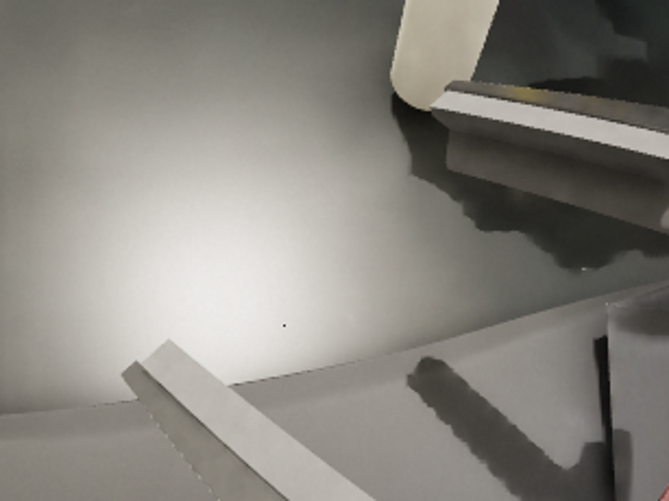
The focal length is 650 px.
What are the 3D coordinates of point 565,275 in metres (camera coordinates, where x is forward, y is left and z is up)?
(0.272, -0.101, -0.011)

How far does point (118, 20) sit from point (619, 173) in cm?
27.1

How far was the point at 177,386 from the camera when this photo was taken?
0.110 m

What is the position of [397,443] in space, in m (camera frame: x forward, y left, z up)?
(0.221, -0.023, -0.067)

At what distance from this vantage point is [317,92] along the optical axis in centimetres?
30.0

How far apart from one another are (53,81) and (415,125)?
0.177 meters

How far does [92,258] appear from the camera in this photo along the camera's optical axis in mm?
253

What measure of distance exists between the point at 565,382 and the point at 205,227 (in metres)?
0.157

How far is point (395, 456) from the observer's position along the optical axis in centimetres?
21.9

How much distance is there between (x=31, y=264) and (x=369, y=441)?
0.504 feet

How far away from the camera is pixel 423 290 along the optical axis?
26.2cm

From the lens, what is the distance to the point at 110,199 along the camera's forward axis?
0.265 m

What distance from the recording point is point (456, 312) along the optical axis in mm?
260

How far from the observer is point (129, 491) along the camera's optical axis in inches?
7.99

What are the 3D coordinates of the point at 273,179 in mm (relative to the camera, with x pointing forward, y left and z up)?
(277, 26, 31)

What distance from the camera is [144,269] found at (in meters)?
0.254
